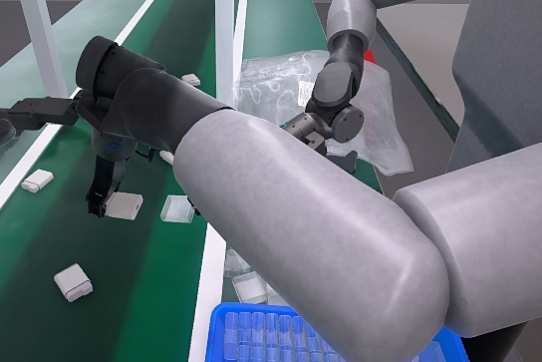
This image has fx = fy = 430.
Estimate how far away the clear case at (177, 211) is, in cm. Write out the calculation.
Actual size ≈ 4.1 cm
Endpoints: (177, 222), (179, 195)
Apparent size = √((179 - 177)² + (222 - 195)²) = 27 px
Distance = focal length × actual size / apparent size = 430 × 4.1 / 27 = 65.3 cm
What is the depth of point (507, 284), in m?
0.199
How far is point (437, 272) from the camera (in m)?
0.202
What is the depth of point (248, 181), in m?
0.258
